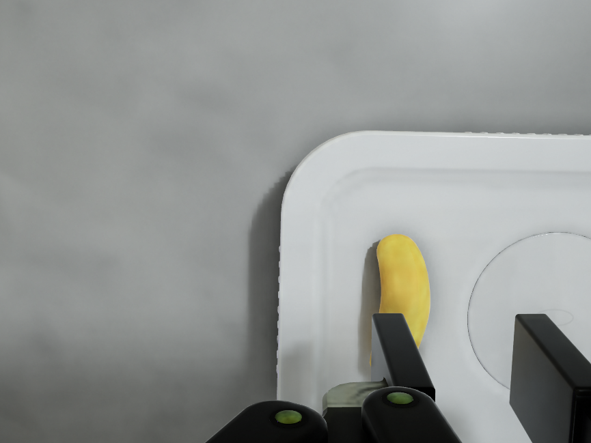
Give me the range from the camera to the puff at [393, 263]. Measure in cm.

Depth: 20.6 cm.

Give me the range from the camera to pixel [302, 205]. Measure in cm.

Depth: 21.6 cm.

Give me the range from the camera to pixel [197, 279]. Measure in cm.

Depth: 25.3 cm.

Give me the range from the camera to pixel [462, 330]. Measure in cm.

Depth: 22.4 cm.

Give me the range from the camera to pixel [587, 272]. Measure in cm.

Depth: 22.3 cm.

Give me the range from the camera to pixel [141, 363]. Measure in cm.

Depth: 25.6 cm.

